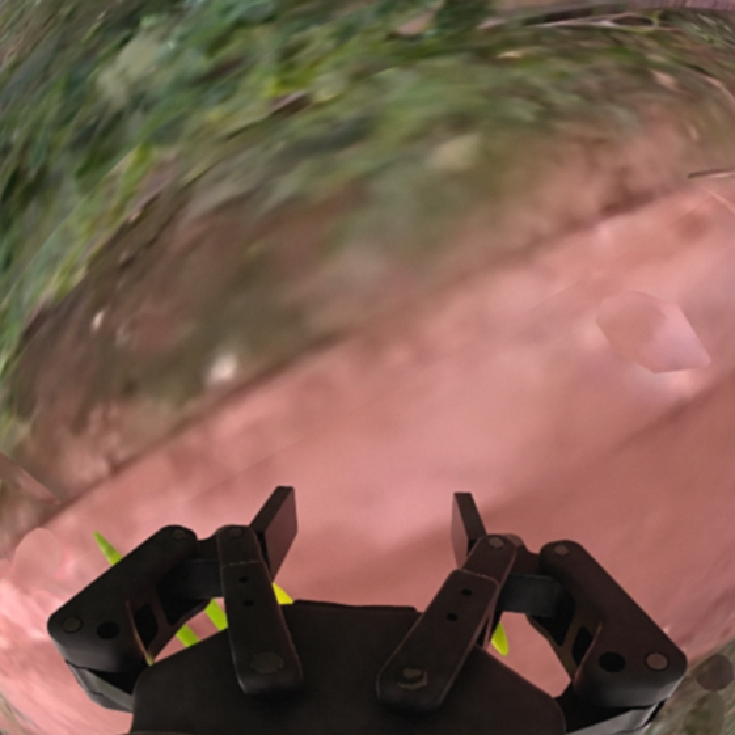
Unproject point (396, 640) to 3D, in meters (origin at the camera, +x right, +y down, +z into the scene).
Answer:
(0.005, 0.057, 0.067)

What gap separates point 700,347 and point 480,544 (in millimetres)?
197

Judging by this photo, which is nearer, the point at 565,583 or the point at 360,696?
the point at 360,696

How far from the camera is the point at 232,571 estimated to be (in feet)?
0.263

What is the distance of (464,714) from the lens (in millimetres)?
46

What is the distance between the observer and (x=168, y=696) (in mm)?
47

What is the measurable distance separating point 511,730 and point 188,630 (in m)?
0.292

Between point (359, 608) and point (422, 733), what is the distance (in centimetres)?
3.7

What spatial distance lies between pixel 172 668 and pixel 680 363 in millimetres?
267

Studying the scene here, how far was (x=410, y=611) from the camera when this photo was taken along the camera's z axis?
7.8 centimetres

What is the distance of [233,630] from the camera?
6.1cm

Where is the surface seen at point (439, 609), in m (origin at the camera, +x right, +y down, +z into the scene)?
(0.014, 0.050, 0.068)

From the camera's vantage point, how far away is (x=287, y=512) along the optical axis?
140 millimetres

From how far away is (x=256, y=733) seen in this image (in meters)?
0.042

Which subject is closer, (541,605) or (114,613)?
(114,613)

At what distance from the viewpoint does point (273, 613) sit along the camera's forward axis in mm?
67
